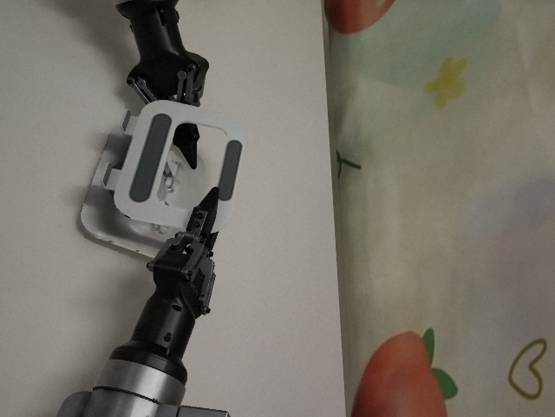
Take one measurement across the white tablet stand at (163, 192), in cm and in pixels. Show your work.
Physical size ≈ 16.8 cm
Edges: (142, 253), (194, 106)
Size in the image = sqrt((194 - 142)^2 + (253 - 106)^2) = 156 px
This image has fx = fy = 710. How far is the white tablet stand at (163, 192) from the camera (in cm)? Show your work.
Depth = focal length * physical size / size in the image = 710 * 16.8 / 156 = 76.5 cm
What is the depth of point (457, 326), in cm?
80.0
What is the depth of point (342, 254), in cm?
99.9
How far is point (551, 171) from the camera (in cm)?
75.6
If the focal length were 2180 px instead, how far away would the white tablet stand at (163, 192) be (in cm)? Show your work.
Depth = focal length * physical size / size in the image = 2180 * 16.8 / 156 = 234.8 cm
